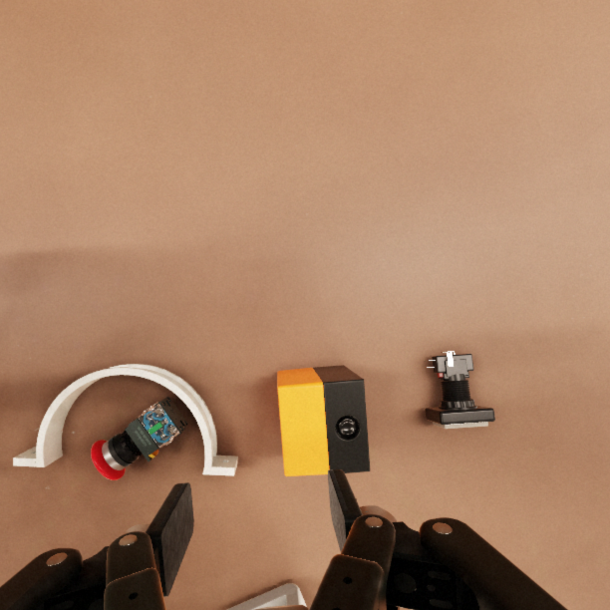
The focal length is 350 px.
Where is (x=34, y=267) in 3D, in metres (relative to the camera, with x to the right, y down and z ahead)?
(-0.256, -0.035, 0.312)

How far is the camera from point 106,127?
32.4cm

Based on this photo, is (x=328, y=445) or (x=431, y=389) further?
(x=431, y=389)

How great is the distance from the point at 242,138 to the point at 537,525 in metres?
0.47

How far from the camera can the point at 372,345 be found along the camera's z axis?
33.6 centimetres

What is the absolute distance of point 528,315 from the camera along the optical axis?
34.9cm

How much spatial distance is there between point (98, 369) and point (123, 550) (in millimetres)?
265

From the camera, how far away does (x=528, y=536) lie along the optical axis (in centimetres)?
34.1

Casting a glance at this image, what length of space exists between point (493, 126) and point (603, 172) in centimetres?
11.1

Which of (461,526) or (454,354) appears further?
(454,354)

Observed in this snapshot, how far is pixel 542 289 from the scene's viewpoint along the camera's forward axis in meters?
0.35

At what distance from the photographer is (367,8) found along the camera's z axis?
0.35m

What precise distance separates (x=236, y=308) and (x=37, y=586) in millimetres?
258

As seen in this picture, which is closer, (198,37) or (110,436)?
(110,436)

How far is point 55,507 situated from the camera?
0.995ft

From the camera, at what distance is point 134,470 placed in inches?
12.26

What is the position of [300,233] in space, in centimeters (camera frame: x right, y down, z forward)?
(-0.6, -6.5, 33.5)
